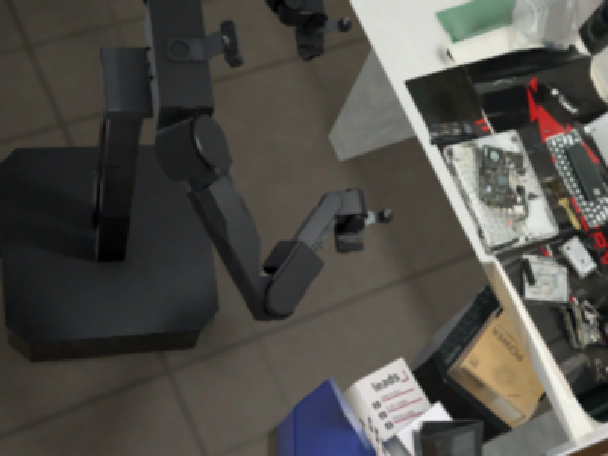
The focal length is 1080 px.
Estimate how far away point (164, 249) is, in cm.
323.0
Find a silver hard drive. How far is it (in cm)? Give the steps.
Pixel: (581, 262)
Edge pixels: (567, 241), (589, 273)
Size in pixels = sqrt((589 - 567)^2 + (273 - 241)^2) = 39 px
Real size ≈ 10.9 cm
Distance from the camera = focal length * real size / size in pixels = 1080 * 10.9 / 39 = 301.8 cm
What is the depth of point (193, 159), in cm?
218.9
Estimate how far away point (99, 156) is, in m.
2.74
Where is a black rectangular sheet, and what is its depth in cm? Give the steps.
Pixel: (455, 84)
Edge pixels: (441, 74), (465, 120)
Size in pixels = sqrt((465 - 441)^2 + (120 - 74)^2) = 52 px
Real size ≈ 15.5 cm
Distance from the camera = focal length * real size / size in pixels = 1080 * 15.5 / 52 = 321.9 cm
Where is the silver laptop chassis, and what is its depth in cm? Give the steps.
Pixel: (522, 234)
Edge pixels: (479, 138), (523, 245)
Size in pixels = sqrt((523 - 479)^2 + (245 - 138)^2) = 116 px
Real size ≈ 33.4 cm
Distance from the camera = focal length * real size / size in pixels = 1080 * 33.4 / 116 = 311.0 cm
